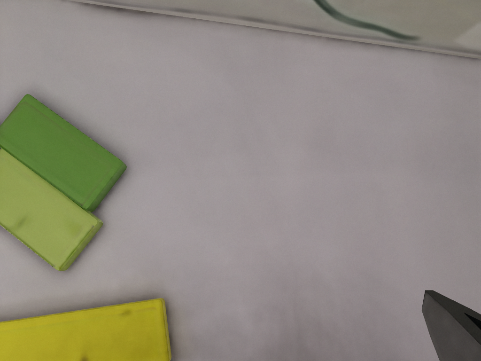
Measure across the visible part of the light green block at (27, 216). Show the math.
Real size: about 3.0 cm
Edges: (13, 235), (52, 186)
Size in pixels = sqrt((52 - 13)^2 + (235 - 186)^2) = 63 px
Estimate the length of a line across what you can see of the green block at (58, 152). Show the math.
Real size: about 6.2 cm
Edges: (8, 115), (110, 190)
Size in pixels = sqrt((110 - 8)^2 + (190 - 115)^2) = 127 px
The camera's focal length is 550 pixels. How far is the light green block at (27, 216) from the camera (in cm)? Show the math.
Depth = focal length * real size / size in pixels = 550 * 3.0 / 63 = 26.2 cm
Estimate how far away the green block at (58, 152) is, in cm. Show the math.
Depth = focal length * real size / size in pixels = 550 * 6.2 / 127 = 26.9 cm
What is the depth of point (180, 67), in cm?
29.2
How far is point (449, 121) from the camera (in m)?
0.290
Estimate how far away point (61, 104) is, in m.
0.288
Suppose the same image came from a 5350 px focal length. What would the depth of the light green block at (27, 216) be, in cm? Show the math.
Depth = focal length * real size / size in pixels = 5350 * 3.0 / 63 = 254.8 cm
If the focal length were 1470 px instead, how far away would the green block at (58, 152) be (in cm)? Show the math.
Depth = focal length * real size / size in pixels = 1470 * 6.2 / 127 = 71.8 cm
